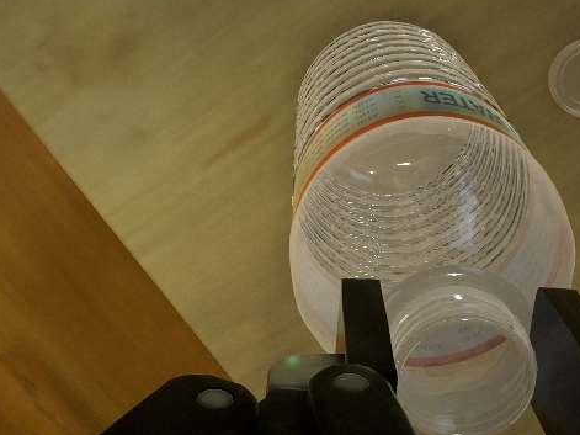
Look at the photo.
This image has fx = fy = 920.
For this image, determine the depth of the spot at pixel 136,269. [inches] approximately 53.4 in
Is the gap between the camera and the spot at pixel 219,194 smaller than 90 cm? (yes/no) yes
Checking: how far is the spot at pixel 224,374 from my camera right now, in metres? approximately 1.417 m
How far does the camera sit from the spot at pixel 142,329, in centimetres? approximately 139.1 cm
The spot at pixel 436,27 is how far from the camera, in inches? approximately 13.8 in
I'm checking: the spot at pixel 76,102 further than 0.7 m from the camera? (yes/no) no
